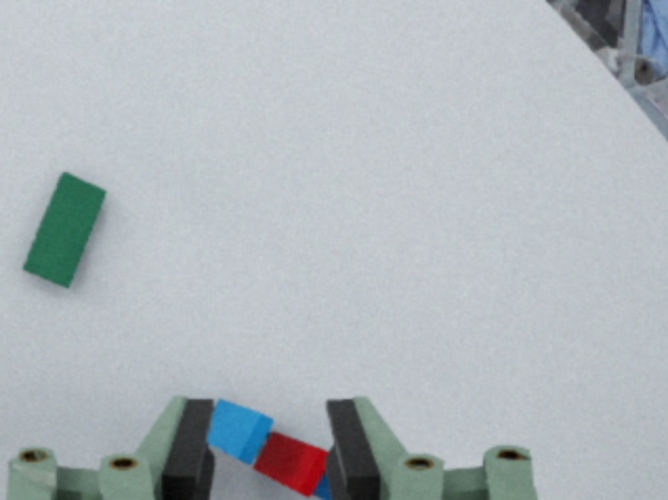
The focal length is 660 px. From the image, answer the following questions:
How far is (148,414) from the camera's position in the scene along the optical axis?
0.887 feet

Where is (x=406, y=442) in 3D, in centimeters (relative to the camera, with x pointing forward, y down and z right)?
(34.0, 10.2, 3.9)

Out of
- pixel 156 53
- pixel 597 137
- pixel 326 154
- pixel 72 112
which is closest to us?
pixel 72 112

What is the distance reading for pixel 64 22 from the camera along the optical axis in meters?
0.26

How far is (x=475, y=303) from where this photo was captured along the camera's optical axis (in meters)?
0.37

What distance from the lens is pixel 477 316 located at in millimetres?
372

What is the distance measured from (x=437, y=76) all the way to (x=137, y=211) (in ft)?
0.64

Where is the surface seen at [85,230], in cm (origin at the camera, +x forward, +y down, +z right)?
(25.5, -0.7, -10.1)

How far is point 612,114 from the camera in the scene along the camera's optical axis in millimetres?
466

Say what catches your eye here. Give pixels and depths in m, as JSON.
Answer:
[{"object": "red domino", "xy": [286, 456], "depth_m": 0.277}, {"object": "green domino", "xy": [55, 236], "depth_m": 0.248}, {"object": "blue domino", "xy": [225, 427], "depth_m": 0.265}]

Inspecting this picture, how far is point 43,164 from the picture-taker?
254mm

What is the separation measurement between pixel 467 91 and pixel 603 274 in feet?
0.55

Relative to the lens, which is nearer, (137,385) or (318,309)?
(137,385)

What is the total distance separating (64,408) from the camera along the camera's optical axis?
25.1 cm

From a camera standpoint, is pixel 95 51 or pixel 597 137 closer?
pixel 95 51

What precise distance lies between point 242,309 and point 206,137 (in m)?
0.08

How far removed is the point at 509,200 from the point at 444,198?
0.176 feet

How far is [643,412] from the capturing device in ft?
1.50
